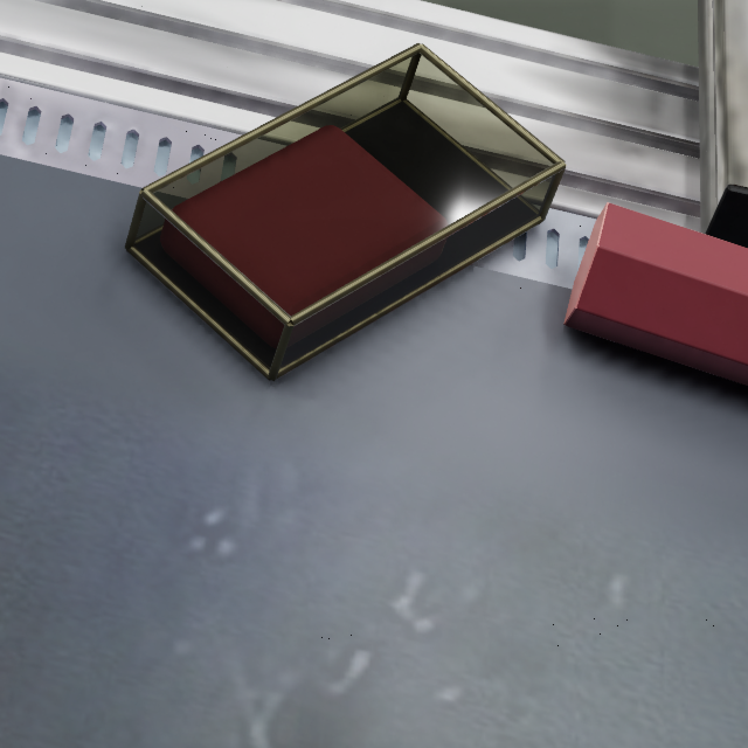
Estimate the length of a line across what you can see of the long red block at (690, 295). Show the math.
Actual size ≈ 4.2 cm
Edges: (670, 359), (710, 236)
Apparent size = √((710 − 670)² + (359 − 236)²) = 129 px
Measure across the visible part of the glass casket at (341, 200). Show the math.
Actual size ≈ 7.4 cm
Edges: (288, 110), (404, 305)
Apparent size = √((404 − 288)² + (305 − 110)²) = 227 px
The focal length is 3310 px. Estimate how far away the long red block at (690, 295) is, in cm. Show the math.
Distance = focal length × actual size / apparent size = 3310 × 4.2 / 129 = 107.8 cm
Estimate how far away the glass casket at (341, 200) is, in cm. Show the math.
Distance = focal length × actual size / apparent size = 3310 × 7.4 / 227 = 107.9 cm
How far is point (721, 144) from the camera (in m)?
1.111
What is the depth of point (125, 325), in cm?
102.8
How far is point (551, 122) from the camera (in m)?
1.152
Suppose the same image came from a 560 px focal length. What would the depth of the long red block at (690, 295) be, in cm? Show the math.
Distance = focal length × actual size / apparent size = 560 × 4.2 / 129 = 18.2 cm
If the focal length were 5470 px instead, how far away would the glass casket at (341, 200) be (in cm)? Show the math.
Distance = focal length × actual size / apparent size = 5470 × 7.4 / 227 = 178.3 cm
